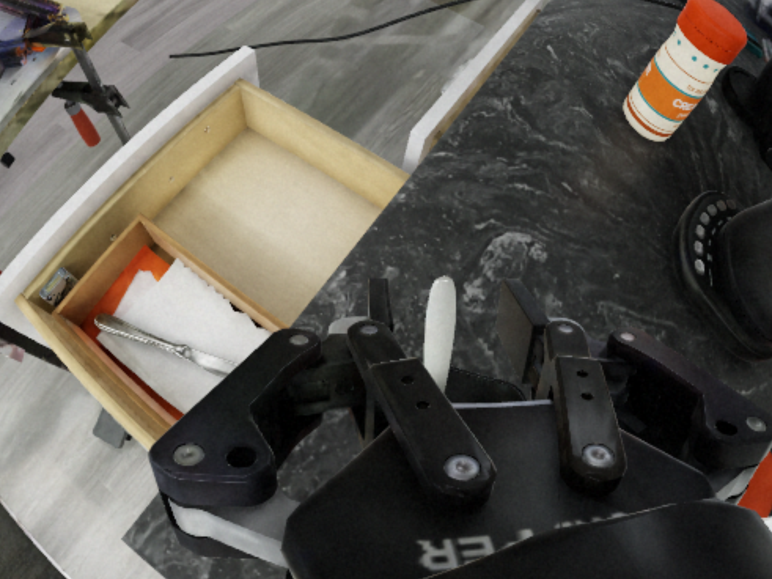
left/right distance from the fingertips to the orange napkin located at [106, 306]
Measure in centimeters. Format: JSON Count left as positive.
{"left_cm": 32.5}
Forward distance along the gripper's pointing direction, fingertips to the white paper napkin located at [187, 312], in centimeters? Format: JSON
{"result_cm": 26.7}
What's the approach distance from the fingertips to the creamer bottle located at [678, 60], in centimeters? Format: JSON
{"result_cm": 25.6}
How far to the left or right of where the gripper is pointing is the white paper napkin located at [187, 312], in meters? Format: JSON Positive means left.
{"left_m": 0.223}
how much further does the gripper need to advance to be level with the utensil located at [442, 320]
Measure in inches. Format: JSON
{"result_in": 1.2}
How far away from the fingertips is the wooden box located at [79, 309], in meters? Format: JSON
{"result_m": 0.435}
